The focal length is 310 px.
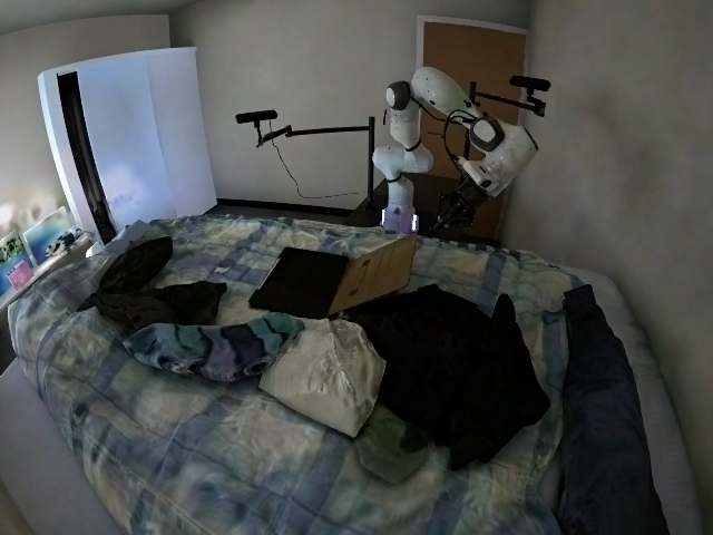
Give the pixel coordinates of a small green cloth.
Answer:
(391, 455)

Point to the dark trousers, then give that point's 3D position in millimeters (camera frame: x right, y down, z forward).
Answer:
(154,300), at (-521, 85, 670)

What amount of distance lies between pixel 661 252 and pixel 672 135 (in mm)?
384

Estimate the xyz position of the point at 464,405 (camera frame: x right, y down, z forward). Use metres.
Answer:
(0.191, 0.245, 0.486)

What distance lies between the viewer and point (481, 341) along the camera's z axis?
1.747 feet

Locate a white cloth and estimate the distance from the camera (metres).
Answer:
[305,381], 0.523 metres

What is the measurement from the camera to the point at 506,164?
624mm

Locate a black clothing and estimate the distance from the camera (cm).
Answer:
[447, 385], 50.7 cm

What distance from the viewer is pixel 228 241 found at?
1.037 metres

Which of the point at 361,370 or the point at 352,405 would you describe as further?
the point at 361,370

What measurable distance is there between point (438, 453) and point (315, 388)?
244 mm

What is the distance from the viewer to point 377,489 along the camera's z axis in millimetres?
392

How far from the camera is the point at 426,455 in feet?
1.468

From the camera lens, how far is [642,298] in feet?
2.337

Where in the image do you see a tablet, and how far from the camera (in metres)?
[301, 274], 0.909 metres

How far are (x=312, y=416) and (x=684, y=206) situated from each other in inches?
44.55

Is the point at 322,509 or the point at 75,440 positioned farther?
the point at 75,440

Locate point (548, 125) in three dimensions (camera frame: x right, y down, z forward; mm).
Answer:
(1302, -963, 1643)

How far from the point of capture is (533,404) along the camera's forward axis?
476 millimetres

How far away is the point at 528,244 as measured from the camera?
6.603ft

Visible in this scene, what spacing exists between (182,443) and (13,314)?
33.91 inches

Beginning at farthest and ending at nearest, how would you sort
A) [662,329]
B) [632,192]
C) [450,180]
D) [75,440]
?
1. [450,180]
2. [632,192]
3. [662,329]
4. [75,440]
